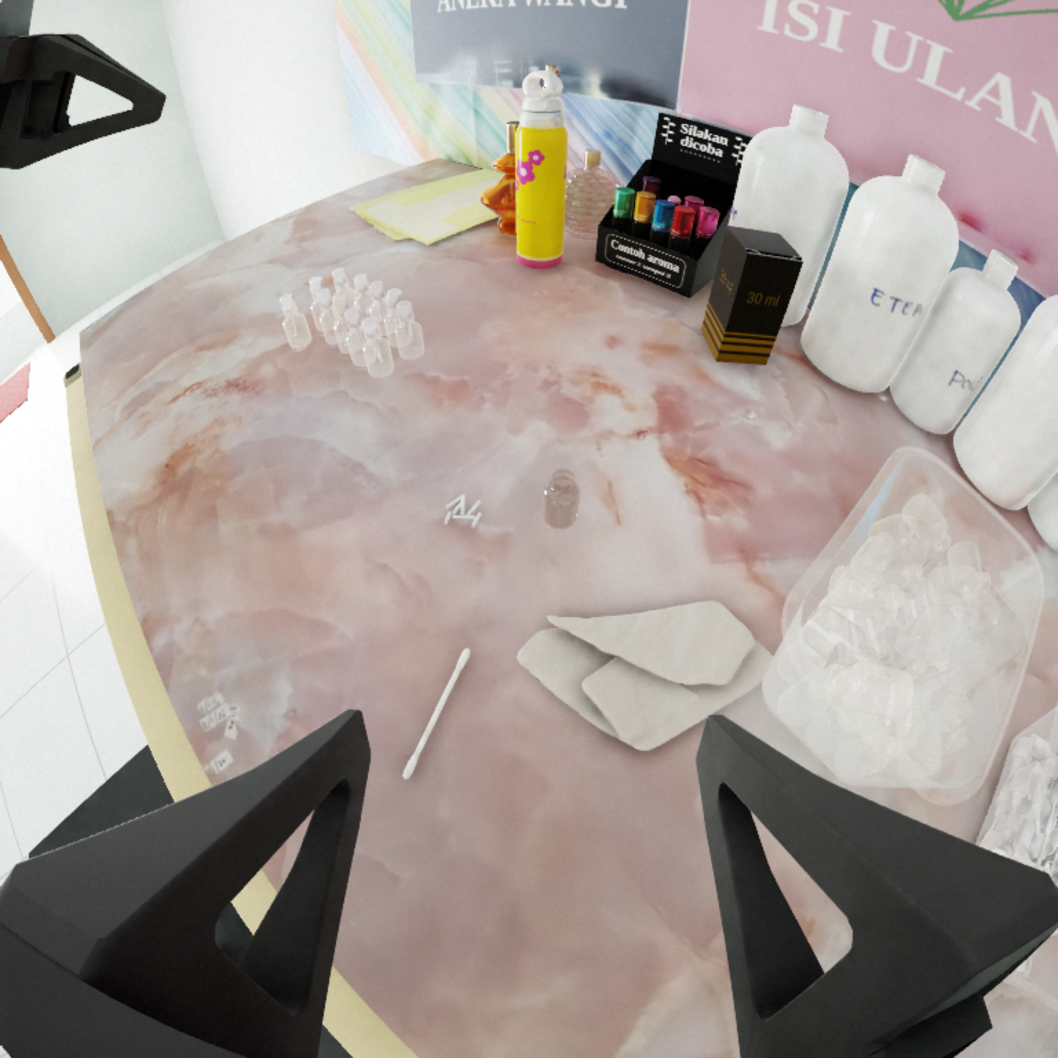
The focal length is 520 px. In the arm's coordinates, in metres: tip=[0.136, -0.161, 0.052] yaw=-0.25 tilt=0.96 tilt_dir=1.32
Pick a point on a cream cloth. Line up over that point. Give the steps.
Cream cloth: pixel (605, 679)
Where the gripper would land: (530, 794)
Offset right in the image ≈ 0.035 m
Offset up in the image ≈ 0.054 m
Image right, in the arm's axes = (cos(yaw), sin(yaw)) = (cos(-0.25), sin(-0.25)) = (0.969, -0.247)
Image up, in the arm's axes = (-sin(yaw), cos(yaw)) = (0.247, 0.969)
Move = offset right × image right + offset up × image up = 0.035 × (0.969, -0.247) + 0.054 × (0.247, 0.969) = (0.047, 0.044) m
Goal = tip + move = (0.136, -0.161) + (0.047, 0.044) = (0.183, -0.117) m
Length of the move = √(0.047² + 0.044²) = 0.064 m
Lined up to begin with (within 0.02 m)? 0.064 ≥ 0.02, so no
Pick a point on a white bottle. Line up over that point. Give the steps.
White bottle: pixel (908, 250)
Where the gripper would land: (530, 794)
Offset right in the image ≈ 0.267 m
Offset up in the image ≈ 0.298 m
Image right, in the arm's axes = (cos(yaw), sin(yaw)) = (cos(-0.25), sin(-0.25)) = (0.969, -0.247)
Image up, in the arm's axes = (-sin(yaw), cos(yaw)) = (0.247, 0.969)
Move = offset right × image right + offset up × image up = 0.267 × (0.969, -0.247) + 0.298 × (0.247, 0.969) = (0.332, 0.223) m
Goal = tip + move = (0.136, -0.161) + (0.332, 0.223) = (0.468, 0.062) m
Length of the move = √(0.332² + 0.223²) = 0.400 m
Lined up to begin with (within 0.02 m)? 0.400 ≥ 0.02, so no
